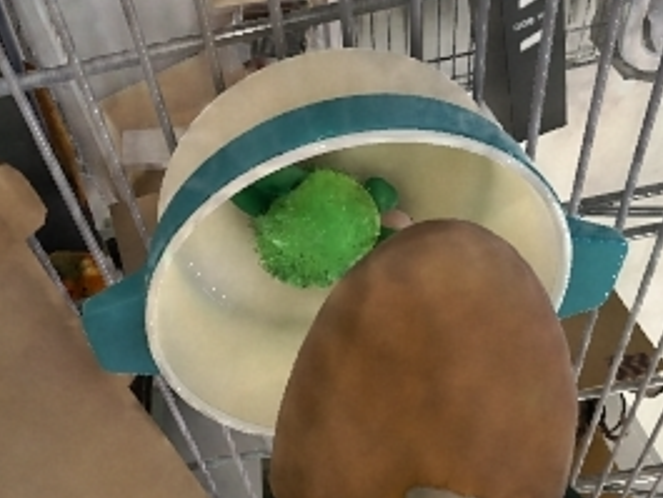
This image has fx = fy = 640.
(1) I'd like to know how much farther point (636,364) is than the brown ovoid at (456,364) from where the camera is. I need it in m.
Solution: 0.766
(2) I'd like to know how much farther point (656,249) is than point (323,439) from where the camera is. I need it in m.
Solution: 0.175
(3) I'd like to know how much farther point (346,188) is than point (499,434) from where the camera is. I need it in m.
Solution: 0.107
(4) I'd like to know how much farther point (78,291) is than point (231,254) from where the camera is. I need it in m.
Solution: 0.420
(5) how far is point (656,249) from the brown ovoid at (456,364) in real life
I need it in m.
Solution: 0.217
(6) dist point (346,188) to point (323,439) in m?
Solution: 0.115
